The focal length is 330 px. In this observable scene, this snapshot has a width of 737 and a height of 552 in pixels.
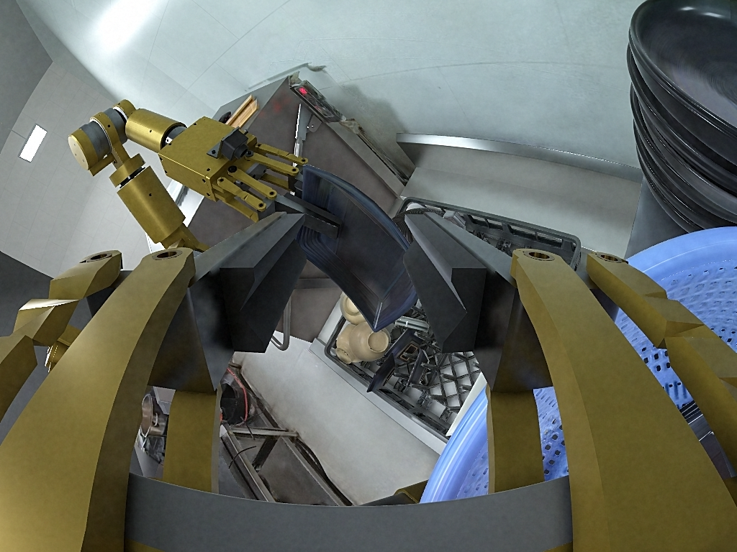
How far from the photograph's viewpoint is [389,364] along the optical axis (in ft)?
2.327

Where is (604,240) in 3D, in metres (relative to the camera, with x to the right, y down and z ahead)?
(0.529, -0.080, 0.593)

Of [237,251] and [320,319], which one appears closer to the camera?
[237,251]

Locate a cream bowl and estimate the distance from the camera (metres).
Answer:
[359, 346], 0.740 metres

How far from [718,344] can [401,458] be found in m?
1.747

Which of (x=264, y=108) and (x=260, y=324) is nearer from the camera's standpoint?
(x=260, y=324)

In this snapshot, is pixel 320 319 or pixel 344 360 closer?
pixel 344 360

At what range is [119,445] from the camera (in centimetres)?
1.5

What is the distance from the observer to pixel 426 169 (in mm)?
992

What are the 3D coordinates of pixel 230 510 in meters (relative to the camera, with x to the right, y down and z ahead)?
(-0.008, 0.014, 0.015)

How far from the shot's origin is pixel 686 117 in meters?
0.112

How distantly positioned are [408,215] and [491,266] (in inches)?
2.58

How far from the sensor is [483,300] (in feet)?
0.214

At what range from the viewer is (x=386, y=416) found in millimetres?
1645

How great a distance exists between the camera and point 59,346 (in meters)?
0.393

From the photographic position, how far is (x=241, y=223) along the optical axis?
2.421 ft

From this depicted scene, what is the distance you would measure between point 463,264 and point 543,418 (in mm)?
229

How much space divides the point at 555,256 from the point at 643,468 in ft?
0.155

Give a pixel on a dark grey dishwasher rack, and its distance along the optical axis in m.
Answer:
[412, 406], 0.696 m
